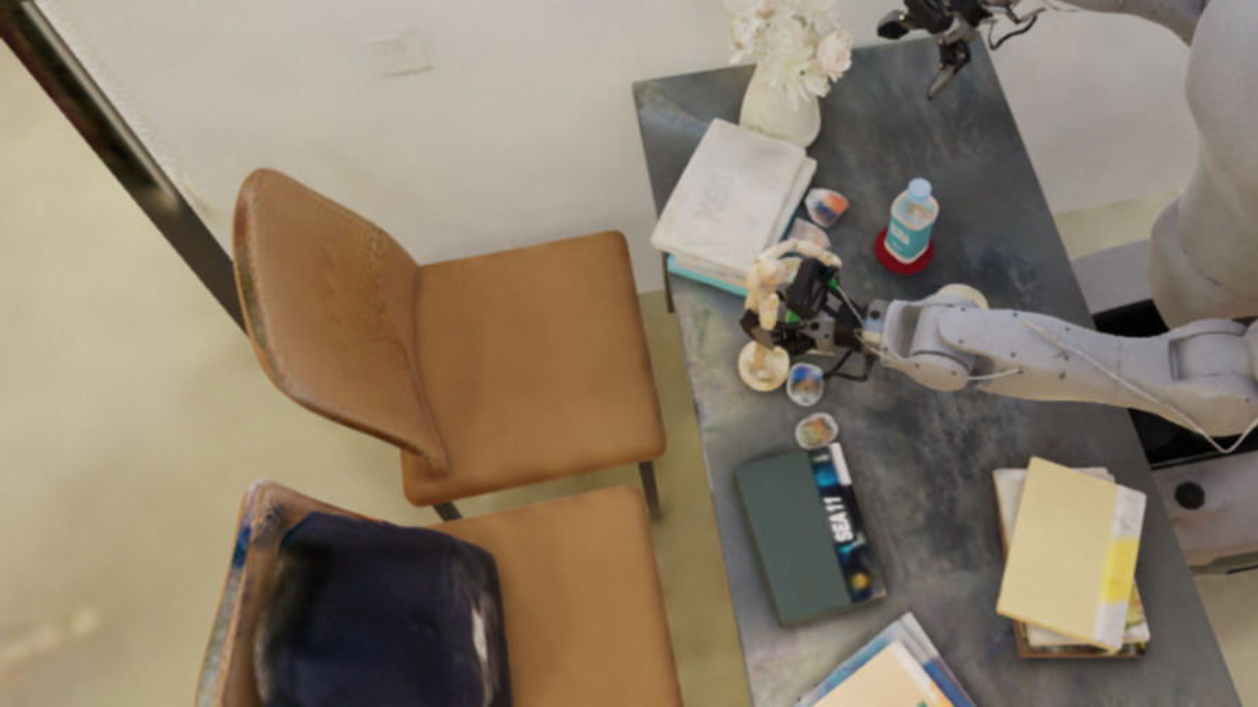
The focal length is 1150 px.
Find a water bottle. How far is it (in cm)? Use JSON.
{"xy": [905, 239], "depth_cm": 166.8}
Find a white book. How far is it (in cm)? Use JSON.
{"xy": [740, 170], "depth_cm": 171.7}
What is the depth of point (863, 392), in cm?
162.9
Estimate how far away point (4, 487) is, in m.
2.337
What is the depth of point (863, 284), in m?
1.713
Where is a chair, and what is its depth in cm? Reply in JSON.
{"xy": [347, 332], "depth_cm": 176.2}
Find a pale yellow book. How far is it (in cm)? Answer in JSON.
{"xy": [1056, 512], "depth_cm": 146.8}
